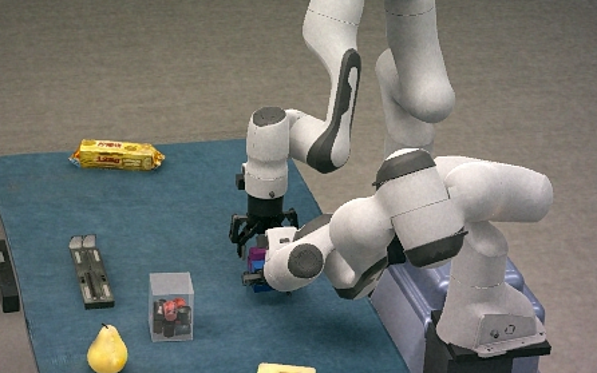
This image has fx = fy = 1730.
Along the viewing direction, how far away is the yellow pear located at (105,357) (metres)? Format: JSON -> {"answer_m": 3.34}
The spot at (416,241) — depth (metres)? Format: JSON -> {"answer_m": 3.07}
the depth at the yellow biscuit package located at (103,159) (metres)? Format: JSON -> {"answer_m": 4.12}
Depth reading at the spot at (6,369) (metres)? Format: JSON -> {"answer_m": 4.73}
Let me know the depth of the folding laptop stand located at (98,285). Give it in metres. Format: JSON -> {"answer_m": 3.64}
